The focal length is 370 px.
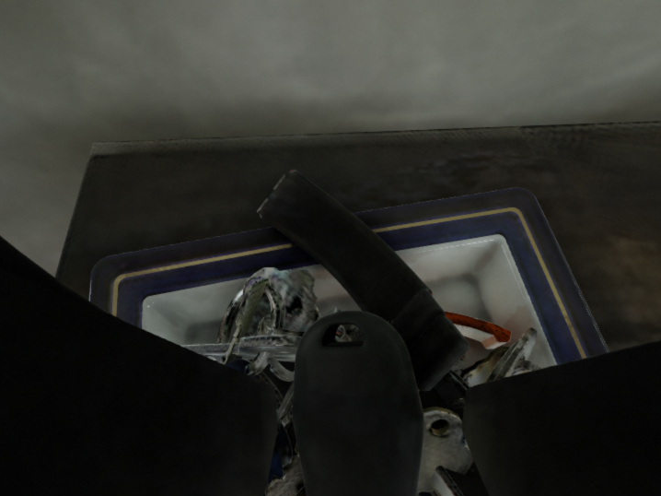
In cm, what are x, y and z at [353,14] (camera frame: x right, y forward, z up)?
(0.8, 13.2, 8.3)

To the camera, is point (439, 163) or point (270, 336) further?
point (439, 163)

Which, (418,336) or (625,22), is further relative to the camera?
(625,22)

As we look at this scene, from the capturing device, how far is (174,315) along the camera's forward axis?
137 millimetres

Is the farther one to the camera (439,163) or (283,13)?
(439,163)

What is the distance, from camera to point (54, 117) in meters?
0.173

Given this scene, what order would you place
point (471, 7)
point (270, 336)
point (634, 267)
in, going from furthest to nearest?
1. point (634, 267)
2. point (471, 7)
3. point (270, 336)

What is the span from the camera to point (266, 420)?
0.241ft

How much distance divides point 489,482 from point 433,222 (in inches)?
3.39

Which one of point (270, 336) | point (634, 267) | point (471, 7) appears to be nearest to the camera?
point (270, 336)

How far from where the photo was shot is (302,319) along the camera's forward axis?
4.70 inches

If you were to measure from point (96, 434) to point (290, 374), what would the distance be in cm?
8.9

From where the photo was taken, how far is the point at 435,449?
9.7 centimetres

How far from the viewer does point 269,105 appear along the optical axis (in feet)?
0.558

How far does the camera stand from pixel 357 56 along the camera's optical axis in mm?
148

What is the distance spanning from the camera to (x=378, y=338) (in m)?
0.085

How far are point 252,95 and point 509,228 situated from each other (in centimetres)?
12.0

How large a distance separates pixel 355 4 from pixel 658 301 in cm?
16.5

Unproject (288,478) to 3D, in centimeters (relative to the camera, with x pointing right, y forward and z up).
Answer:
(-1.1, 9.8, -6.0)

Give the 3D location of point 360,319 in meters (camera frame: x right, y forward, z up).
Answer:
(0.007, 0.088, -0.017)

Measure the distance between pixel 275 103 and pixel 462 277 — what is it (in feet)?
0.365

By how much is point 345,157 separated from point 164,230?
0.090m

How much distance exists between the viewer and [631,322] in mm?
146
